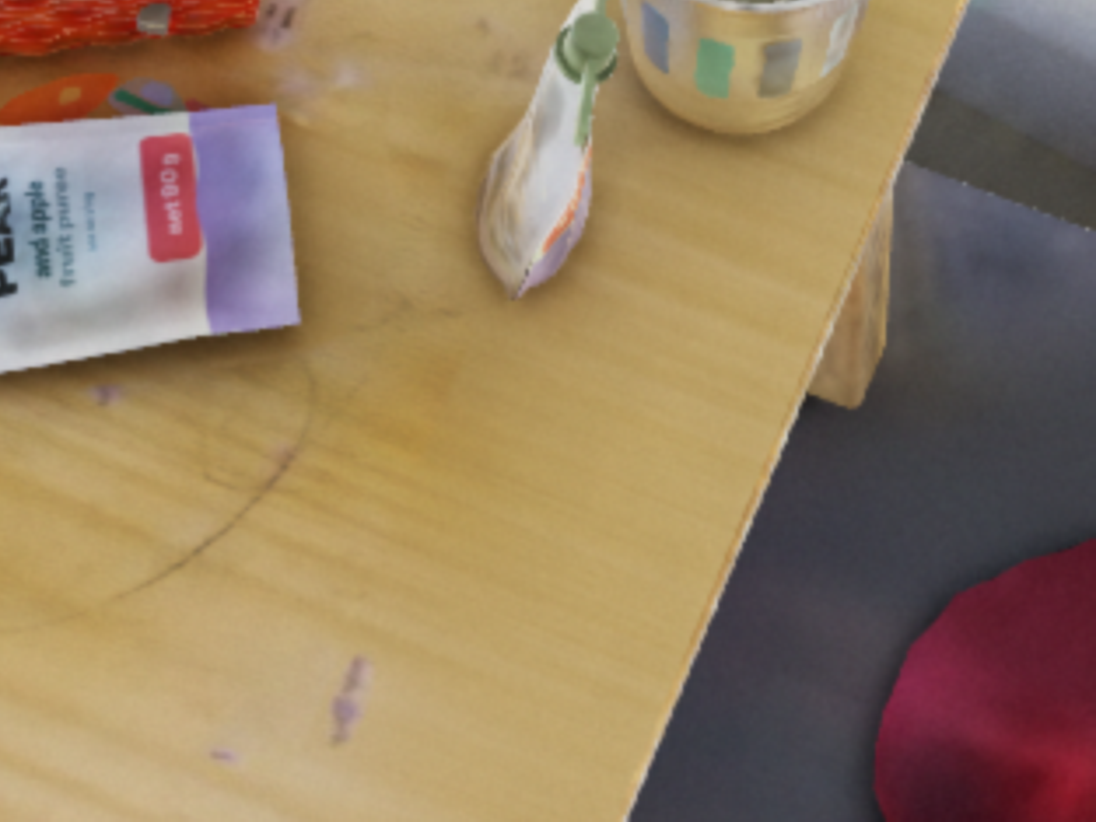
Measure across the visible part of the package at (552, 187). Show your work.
Real size ≈ 3.5 cm
Endpoints: (493, 154), (587, 207)
Apparent size = √((587 − 493)² + (207 − 154)²) = 108 px
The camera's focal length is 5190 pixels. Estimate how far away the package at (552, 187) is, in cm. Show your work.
Depth = focal length × real size ÷ apparent size = 5190 × 3.5 ÷ 108 = 168.2 cm
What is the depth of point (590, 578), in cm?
153.5
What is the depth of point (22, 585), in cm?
154.4
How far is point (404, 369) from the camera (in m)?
1.563
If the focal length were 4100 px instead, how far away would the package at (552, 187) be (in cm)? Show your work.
Depth = focal length × real size ÷ apparent size = 4100 × 3.5 ÷ 108 = 132.9 cm
